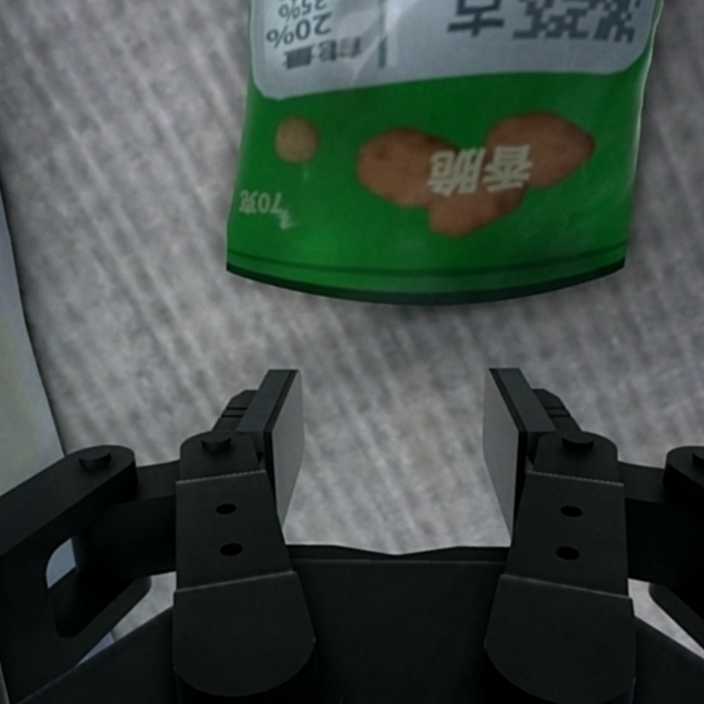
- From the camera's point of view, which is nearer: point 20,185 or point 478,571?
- I'd say point 478,571.
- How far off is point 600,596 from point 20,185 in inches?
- Best guess: 7.3 inches.
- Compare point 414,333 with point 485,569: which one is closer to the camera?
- Point 485,569 is nearer the lens.
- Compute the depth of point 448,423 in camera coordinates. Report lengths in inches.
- The camera is 8.0 inches from point 448,423.
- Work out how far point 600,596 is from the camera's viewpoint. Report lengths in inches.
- Depth: 2.5 inches.
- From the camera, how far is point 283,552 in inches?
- Approximately 3.0 inches.
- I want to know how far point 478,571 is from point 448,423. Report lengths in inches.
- Somewhere around 4.9 inches.
